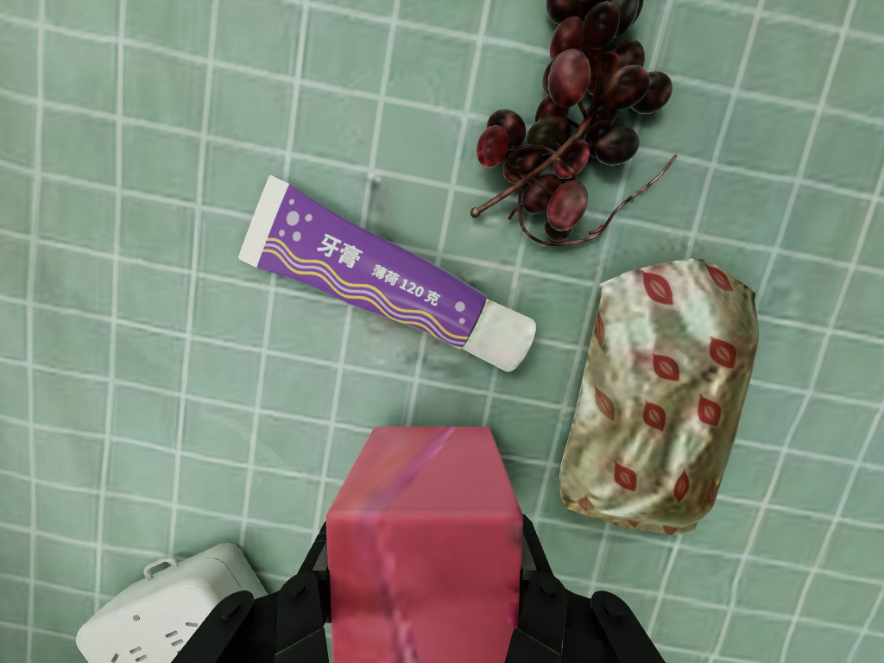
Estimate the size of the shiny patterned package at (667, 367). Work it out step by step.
True span ~ 16.2 cm
Endpoints: (632, 529), (691, 259)
Apparent span = sqrt((691 - 632)**2 + (529 - 259)**2) = 276 px
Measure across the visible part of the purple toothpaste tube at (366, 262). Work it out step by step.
True span ~ 4.0 cm
Endpoints: (347, 302), (379, 236)
Apparent span = sqrt((379 - 347)**2 + (302 - 236)**2) = 73 px
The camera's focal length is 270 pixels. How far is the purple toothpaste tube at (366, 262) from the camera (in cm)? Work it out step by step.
Depth = focal length * true span / apparent span = 270 * 4.0 / 73 = 14.8 cm
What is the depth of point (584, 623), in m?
0.086
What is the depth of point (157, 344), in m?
0.172
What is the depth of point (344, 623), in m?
0.101
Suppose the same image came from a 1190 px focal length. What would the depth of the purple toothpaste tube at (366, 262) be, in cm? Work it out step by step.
Depth = focal length * true span / apparent span = 1190 * 4.0 / 73 = 65.2 cm
